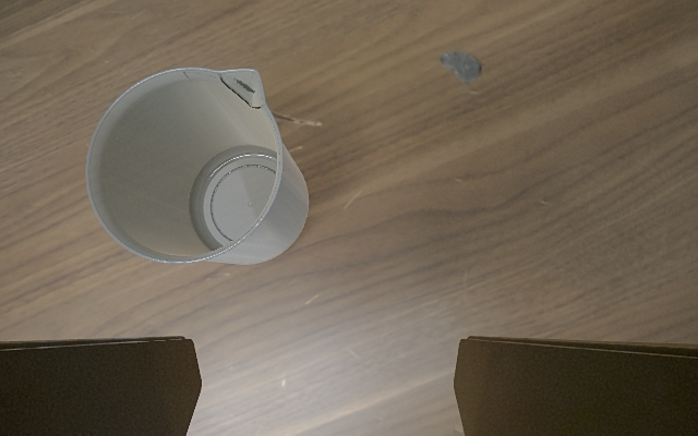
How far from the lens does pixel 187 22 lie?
0.30 meters

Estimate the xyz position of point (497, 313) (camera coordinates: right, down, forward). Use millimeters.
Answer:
(79, 51, 259)

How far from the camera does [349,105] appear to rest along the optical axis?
282mm

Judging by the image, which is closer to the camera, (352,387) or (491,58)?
(352,387)

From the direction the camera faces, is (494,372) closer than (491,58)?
Yes

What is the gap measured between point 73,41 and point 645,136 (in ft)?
1.12

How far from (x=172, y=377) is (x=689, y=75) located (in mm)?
310

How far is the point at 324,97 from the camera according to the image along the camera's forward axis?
11.19 inches

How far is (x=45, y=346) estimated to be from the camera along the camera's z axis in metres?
0.04

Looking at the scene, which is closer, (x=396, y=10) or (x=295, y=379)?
(x=295, y=379)

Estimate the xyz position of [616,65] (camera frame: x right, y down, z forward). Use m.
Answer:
(0.151, -0.086, 0.274)

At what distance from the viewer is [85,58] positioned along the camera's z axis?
30.0 cm

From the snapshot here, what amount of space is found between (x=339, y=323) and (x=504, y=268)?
94 mm

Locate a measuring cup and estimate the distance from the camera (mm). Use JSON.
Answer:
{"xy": [216, 176], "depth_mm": 279}

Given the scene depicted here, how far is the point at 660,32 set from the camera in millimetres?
275

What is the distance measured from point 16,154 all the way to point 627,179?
35.4 centimetres

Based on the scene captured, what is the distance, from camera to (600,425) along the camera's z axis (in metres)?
0.04

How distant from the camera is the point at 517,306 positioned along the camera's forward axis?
259mm
